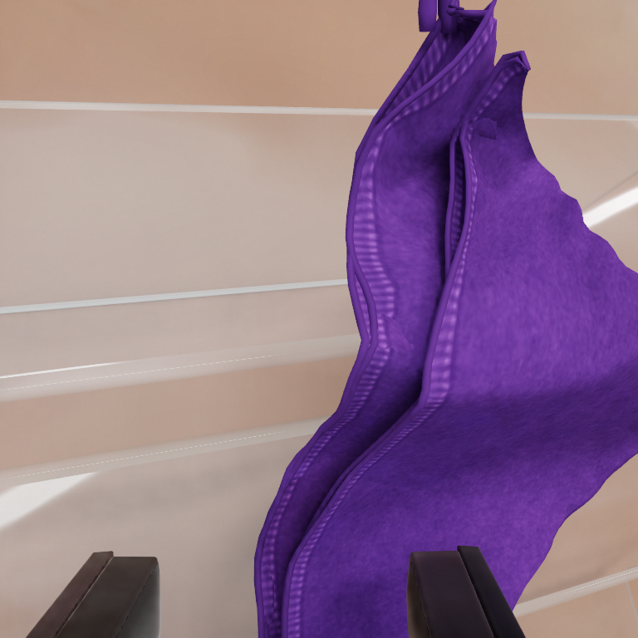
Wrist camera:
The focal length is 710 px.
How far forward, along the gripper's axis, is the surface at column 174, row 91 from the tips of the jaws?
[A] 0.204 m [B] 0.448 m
A

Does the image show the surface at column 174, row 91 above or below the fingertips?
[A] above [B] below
A

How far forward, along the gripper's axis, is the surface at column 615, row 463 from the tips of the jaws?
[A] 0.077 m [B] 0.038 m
A

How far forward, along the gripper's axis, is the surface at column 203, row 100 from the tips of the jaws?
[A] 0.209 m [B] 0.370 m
A

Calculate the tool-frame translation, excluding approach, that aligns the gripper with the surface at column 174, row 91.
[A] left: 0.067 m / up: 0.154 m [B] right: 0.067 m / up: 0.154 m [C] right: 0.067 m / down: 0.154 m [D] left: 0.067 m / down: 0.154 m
A

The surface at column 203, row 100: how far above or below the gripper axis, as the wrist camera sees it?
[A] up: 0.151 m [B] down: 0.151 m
A

